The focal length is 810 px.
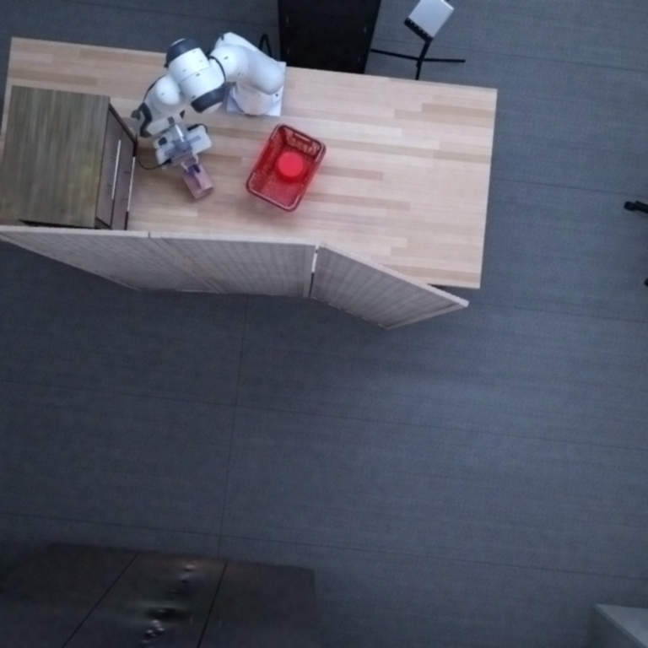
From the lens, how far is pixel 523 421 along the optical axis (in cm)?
380.7

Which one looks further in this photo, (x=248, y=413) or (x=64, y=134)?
(x=248, y=413)

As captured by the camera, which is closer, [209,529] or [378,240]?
[378,240]

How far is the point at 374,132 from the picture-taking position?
3047 millimetres

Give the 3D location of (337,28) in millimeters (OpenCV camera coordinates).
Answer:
(52, -1172, 3211)

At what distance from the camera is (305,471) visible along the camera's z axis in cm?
376.4

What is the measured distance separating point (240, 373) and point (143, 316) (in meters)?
0.522

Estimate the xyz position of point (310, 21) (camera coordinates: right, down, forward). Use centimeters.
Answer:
(-5.5, -118.5, 317.5)

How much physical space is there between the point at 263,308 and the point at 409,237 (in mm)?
995

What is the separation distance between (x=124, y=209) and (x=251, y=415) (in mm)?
1246

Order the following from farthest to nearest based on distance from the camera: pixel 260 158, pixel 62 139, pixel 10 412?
pixel 10 412, pixel 260 158, pixel 62 139

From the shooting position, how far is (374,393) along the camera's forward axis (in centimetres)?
378.9

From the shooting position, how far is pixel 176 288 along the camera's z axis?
144.39 inches

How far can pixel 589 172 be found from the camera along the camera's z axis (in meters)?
3.864

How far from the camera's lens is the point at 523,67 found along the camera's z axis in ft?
12.706

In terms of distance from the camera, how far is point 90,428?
3.739 meters

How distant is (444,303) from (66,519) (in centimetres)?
237.1
